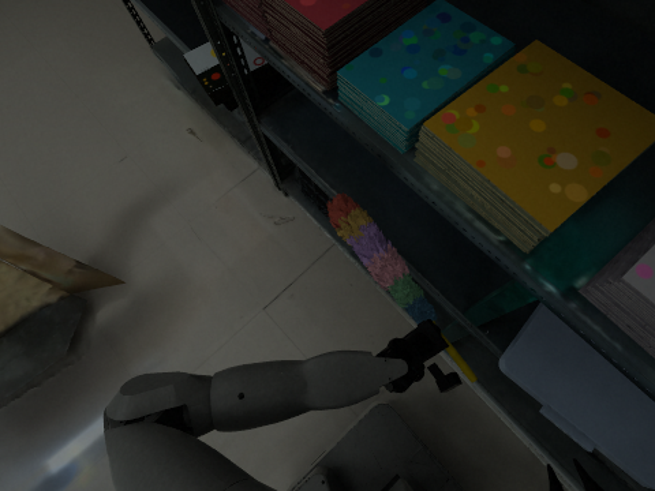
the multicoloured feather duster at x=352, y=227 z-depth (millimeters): 879
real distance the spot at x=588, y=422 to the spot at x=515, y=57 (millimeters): 837
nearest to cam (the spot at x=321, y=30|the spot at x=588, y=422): spot at x=321, y=30
